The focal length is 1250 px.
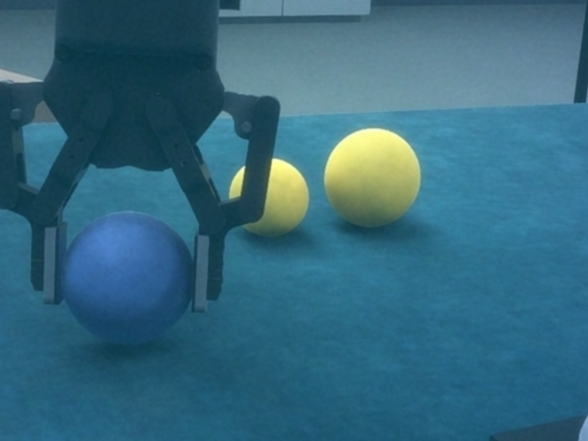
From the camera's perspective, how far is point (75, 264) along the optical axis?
57.4 centimetres

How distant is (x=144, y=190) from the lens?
0.848 m

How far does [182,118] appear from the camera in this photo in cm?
57.3

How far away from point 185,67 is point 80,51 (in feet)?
0.158

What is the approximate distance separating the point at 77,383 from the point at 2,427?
51 millimetres

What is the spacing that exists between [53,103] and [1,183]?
4.4 centimetres

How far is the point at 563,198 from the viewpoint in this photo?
0.885m

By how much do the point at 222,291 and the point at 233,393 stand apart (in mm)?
124

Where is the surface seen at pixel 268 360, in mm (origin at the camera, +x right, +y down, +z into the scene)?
(-12, 68, 600)

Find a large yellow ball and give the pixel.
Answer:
(371, 163)

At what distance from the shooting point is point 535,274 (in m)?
0.734

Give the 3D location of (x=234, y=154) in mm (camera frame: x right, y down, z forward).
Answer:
(-46, -50, 946)

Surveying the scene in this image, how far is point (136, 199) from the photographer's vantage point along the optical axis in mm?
829

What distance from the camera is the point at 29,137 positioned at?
95.9cm

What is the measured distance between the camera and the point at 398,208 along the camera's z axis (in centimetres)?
77.8

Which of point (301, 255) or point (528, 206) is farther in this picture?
point (528, 206)

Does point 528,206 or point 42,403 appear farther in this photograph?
point 528,206

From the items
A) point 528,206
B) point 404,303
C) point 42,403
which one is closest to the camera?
point 42,403
